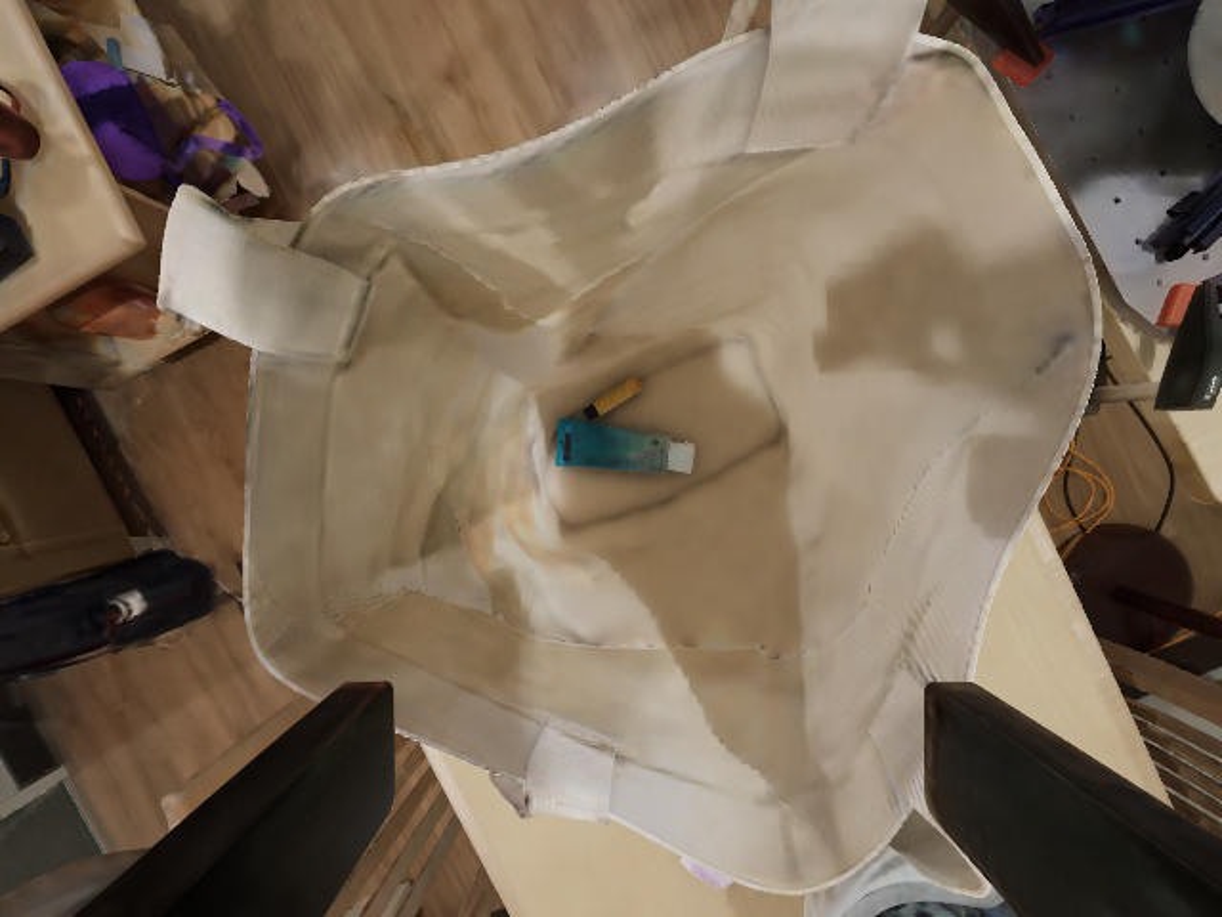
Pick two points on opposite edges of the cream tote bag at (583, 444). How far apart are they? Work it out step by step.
Physical size ≈ 24.6 cm
Endpoints: (246, 441), (1067, 450)
Apparent size = √((1067 − 246)² + (450 − 441)²) = 821 px
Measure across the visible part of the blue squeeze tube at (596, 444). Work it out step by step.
Physical size ≈ 12.0 cm
Endpoints: (557, 441), (667, 450)
Apparent size = √((667 − 557)² + (450 − 441)²) = 110 px
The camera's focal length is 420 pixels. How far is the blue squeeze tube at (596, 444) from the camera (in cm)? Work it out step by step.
Depth = focal length × physical size ÷ apparent size = 420 × 12.0 ÷ 110 = 45.8 cm
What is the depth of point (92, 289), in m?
1.067
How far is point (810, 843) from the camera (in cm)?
16.1
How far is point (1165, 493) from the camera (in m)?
1.144
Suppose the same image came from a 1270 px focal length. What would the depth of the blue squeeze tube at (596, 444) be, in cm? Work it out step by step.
Depth = focal length × physical size ÷ apparent size = 1270 × 12.0 ÷ 110 = 138.5 cm
